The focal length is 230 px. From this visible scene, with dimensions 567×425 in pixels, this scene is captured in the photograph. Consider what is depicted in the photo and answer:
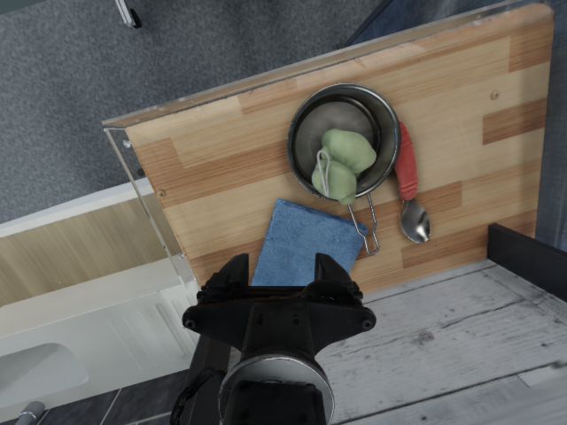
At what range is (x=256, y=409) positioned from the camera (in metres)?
0.066

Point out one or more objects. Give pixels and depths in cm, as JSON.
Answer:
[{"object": "spoon", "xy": [416, 231], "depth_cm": 25.7}]

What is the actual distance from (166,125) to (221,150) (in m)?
0.052

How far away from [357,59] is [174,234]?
0.241 meters

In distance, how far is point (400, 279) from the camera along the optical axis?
0.927 ft

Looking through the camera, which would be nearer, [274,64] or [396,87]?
[396,87]

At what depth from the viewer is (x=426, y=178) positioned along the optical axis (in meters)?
0.244

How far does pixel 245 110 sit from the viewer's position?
8.23 inches

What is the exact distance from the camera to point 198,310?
0.119 m

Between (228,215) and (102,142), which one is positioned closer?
(228,215)

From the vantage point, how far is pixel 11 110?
2.300 ft

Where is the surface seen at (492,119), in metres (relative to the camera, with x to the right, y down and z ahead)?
(0.208, -0.093, 0.230)

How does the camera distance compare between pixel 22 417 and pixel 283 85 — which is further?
pixel 22 417

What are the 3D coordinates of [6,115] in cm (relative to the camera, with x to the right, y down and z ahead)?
(-84.5, -29.6, 70.4)

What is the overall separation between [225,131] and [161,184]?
8.1 centimetres

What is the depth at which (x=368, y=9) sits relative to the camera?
2.283 feet

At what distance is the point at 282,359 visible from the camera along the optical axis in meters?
0.074

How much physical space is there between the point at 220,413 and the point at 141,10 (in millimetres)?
940
